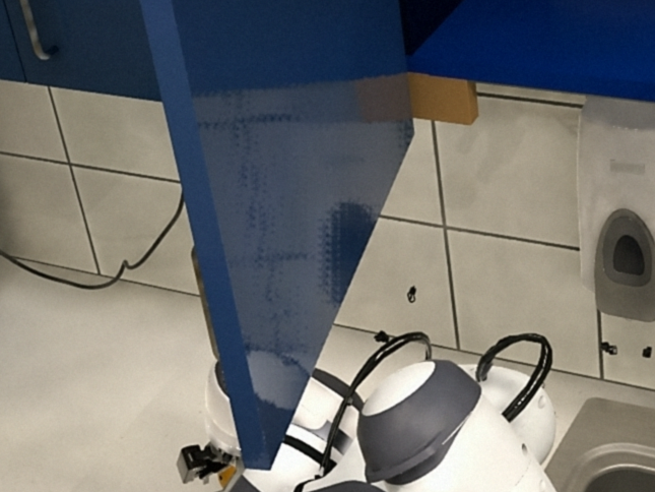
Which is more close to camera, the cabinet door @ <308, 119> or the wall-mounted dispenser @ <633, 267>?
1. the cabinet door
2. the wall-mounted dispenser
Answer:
1
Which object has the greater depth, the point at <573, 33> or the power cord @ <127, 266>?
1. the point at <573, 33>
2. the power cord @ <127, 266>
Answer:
2
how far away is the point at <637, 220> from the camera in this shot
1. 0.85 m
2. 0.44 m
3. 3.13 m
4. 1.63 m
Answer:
4
